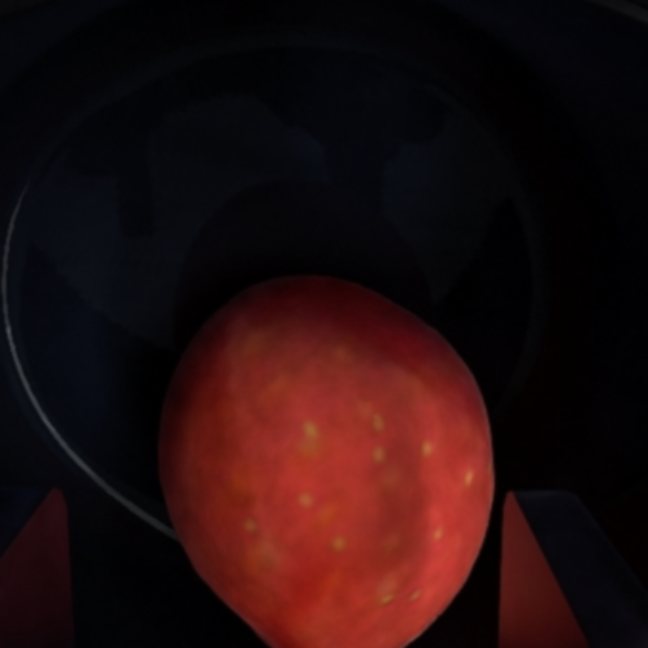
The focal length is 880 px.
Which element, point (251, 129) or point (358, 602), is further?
point (251, 129)

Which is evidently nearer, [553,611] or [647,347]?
[553,611]

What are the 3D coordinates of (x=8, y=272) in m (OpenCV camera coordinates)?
(-0.050, -0.008, 0.138)

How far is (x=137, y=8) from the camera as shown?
11.8cm

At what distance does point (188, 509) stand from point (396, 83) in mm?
69

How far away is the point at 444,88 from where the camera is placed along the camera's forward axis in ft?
0.43

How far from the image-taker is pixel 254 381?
10.9 cm

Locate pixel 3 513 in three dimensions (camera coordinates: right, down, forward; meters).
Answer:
(-0.028, 0.017, 0.078)

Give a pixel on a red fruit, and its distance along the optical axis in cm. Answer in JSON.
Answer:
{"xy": [304, 395], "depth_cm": 10.7}

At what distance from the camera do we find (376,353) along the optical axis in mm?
111

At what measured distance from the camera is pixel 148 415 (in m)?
0.15

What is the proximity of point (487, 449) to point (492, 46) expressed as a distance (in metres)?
0.06

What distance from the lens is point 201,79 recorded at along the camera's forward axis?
0.423 ft

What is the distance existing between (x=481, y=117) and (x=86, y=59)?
0.06 metres

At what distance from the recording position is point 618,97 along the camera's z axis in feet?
0.31

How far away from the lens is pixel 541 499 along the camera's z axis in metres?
0.08

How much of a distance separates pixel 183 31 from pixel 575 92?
0.06 meters

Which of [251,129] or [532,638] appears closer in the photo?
[532,638]
